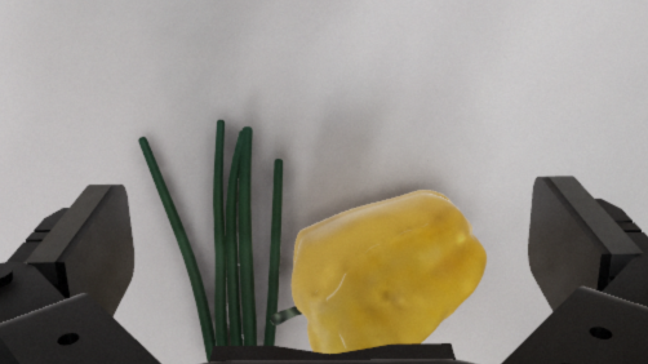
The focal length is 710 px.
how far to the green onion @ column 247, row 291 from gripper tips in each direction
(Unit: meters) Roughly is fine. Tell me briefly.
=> Roughly 0.04 m left, 0.12 m down and 0.17 m forward.
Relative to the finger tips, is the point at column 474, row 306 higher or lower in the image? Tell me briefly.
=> The point at column 474, row 306 is lower in the image.
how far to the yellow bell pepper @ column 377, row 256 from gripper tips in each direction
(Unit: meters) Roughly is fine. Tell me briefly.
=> Roughly 0.02 m right, 0.08 m down and 0.13 m forward.
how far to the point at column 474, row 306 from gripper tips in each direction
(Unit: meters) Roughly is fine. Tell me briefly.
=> Roughly 0.08 m right, 0.14 m down and 0.19 m forward.
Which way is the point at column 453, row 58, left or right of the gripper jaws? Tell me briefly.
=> From what I can see, right.
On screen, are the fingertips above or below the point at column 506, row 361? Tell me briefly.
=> In the 2D image, the fingertips are above the point at column 506, row 361.
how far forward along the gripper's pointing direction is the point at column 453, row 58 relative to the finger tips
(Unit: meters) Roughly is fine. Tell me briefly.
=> I'd say 0.18 m.
